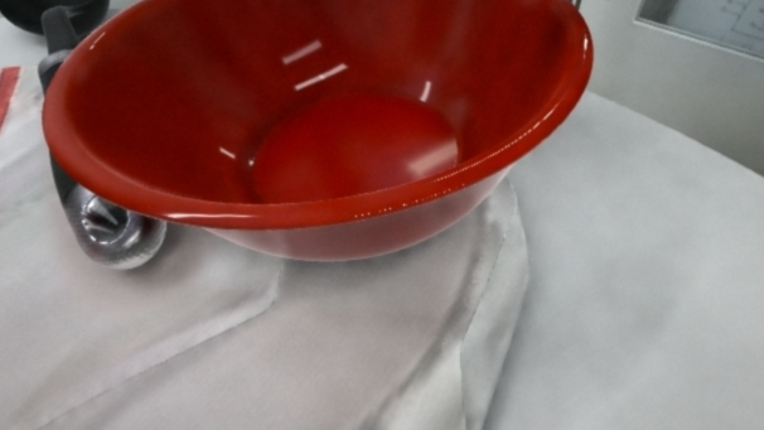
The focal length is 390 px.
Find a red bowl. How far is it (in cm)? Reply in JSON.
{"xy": [332, 44], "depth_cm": 19.2}
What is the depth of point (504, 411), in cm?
11.3
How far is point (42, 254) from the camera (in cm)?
14.6
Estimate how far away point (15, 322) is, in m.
0.13
